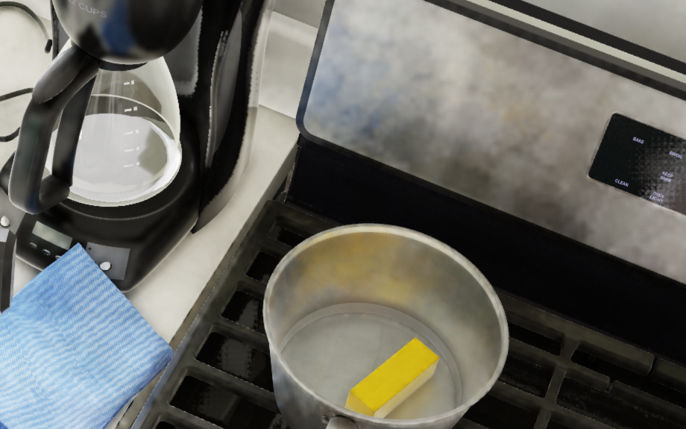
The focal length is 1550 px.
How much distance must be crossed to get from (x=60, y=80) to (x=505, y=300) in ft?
1.42

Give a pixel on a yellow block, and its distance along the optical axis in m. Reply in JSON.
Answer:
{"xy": [408, 376], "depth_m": 1.250}

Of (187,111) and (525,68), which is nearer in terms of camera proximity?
(525,68)

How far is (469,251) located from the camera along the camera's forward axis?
4.623 feet

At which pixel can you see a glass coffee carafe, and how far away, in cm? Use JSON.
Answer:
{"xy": [109, 154], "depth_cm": 130.9}

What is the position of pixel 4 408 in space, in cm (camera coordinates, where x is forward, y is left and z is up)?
(122.8, 26.8, -15.3)

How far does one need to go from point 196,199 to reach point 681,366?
0.45 m

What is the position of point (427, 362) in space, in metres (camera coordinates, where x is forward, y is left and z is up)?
(1.262, -0.069, -0.120)

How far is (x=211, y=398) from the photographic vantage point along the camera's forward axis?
129.1cm

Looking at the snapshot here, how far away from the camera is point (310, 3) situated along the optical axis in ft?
4.83

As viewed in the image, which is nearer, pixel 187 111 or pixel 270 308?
pixel 270 308

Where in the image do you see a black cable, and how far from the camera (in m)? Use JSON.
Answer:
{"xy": [9, 4], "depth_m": 1.558}

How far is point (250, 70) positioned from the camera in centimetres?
133.4

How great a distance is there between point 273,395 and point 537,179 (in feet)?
0.93

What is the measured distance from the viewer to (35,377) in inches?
49.86

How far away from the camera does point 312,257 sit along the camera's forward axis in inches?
49.37

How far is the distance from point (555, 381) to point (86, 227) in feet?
1.38

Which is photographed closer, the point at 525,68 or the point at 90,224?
the point at 525,68

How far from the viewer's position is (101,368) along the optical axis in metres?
1.28

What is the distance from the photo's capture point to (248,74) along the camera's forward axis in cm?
133.5
